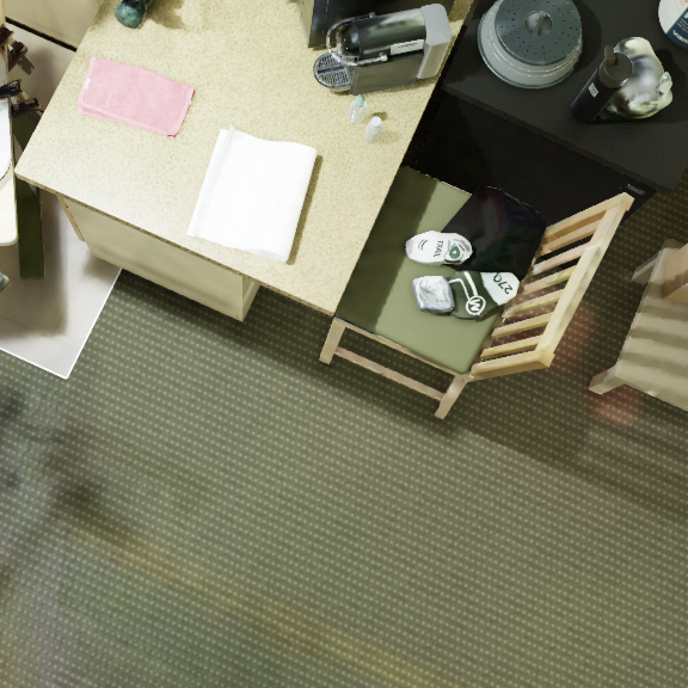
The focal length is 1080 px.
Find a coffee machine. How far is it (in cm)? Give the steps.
Position in the image: (421, 38)
Edges: (314, 63), (451, 36)
Apparent span = √((451 − 314)² + (63 − 36)²) = 140 px
Real span ≈ 33.6 cm
Distance = focal length × real span / apparent span = 1080 × 33.6 / 140 = 259.2 cm
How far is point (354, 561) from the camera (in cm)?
327.5
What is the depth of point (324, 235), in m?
2.578
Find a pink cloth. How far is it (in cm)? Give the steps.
Position in the image: (124, 105)
Edges: (83, 82), (187, 111)
Apparent span = √((187 − 83)² + (111 − 82)²) = 108 px
Real span ≈ 26.3 cm
Distance = focal length × real span / apparent span = 1080 × 26.3 / 108 = 263.0 cm
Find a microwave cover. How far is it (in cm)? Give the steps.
Position in the image: (532, 25)
Edges: (478, 44), (582, 44)
Apparent span = 582 − 478 = 104 px
Real span ≈ 25.6 cm
Distance = focal length × real span / apparent span = 1080 × 25.6 / 104 = 265.8 cm
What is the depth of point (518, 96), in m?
2.681
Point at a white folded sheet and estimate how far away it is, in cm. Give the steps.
Position in the image: (275, 173)
Edges: (237, 248), (267, 141)
Apparent span = √((267 − 237)² + (248 − 141)²) = 111 px
Real span ≈ 27.9 cm
Distance = focal length × real span / apparent span = 1080 × 27.9 / 111 = 271.5 cm
